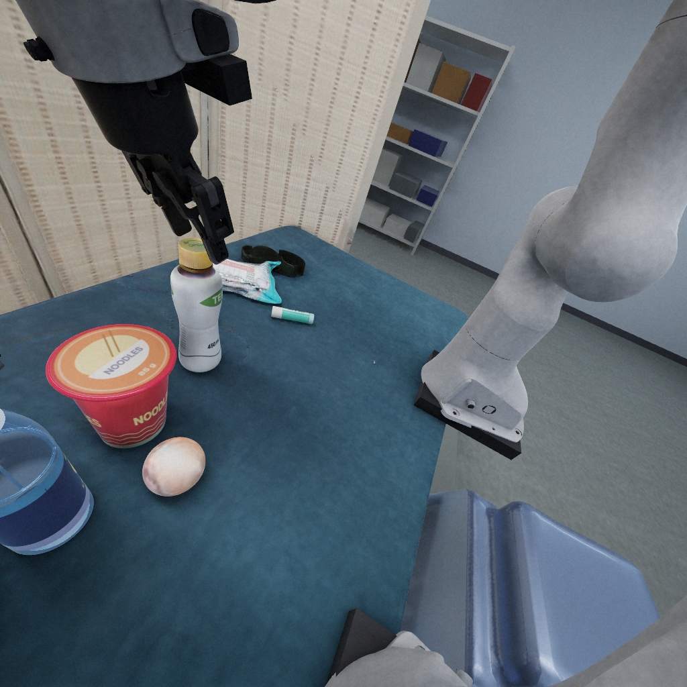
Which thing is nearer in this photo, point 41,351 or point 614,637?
point 614,637

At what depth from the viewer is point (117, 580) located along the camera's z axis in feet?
0.905

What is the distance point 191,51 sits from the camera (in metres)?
0.212

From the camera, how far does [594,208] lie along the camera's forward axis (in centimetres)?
31.0

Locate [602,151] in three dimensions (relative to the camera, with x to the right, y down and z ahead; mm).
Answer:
(287, -213, 316)

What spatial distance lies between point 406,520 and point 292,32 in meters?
1.103

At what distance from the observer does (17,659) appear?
229mm

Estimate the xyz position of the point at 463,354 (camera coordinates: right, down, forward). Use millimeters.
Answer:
(214, 20, 507)

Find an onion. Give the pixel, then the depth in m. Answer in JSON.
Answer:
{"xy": [185, 466], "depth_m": 0.312}

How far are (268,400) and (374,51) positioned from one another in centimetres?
92.2

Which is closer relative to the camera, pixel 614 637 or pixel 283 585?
pixel 283 585

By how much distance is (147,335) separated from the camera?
1.107 feet

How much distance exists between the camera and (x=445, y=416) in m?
0.531

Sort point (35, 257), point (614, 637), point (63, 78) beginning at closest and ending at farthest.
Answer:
point (614, 637) → point (63, 78) → point (35, 257)

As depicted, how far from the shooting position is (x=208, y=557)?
30.8 cm

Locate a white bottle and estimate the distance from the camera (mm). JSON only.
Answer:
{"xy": [194, 316], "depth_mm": 390}

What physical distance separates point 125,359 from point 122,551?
19.7cm

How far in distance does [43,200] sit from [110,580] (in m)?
0.775

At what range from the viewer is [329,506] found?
1.254ft

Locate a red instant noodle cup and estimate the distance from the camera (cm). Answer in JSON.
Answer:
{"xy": [82, 372], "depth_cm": 28.3}
